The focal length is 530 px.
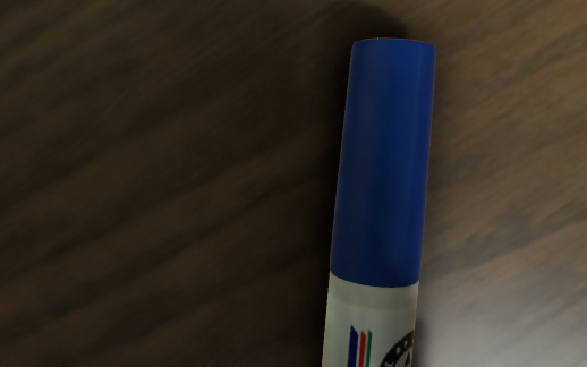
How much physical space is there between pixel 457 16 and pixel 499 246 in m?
0.042

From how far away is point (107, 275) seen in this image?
100 millimetres

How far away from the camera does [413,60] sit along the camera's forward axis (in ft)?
0.259

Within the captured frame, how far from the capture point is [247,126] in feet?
0.314

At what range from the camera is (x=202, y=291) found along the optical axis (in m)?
0.100

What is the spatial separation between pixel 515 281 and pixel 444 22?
49mm

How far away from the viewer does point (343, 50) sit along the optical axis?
0.306 feet

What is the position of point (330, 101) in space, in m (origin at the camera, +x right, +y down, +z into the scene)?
(0.007, -0.015, 0.095)

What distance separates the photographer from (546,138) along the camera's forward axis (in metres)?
0.094

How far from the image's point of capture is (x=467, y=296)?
9.8 centimetres

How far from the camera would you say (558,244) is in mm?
96

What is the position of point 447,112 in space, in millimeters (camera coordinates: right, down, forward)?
(28, -13, 94)

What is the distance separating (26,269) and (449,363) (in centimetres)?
8.1

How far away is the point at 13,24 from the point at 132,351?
64mm

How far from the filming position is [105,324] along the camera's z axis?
0.101m

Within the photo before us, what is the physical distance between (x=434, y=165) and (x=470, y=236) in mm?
15

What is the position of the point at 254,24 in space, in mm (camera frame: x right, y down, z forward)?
(-7, -28, 93)

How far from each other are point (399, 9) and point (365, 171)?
0.032m
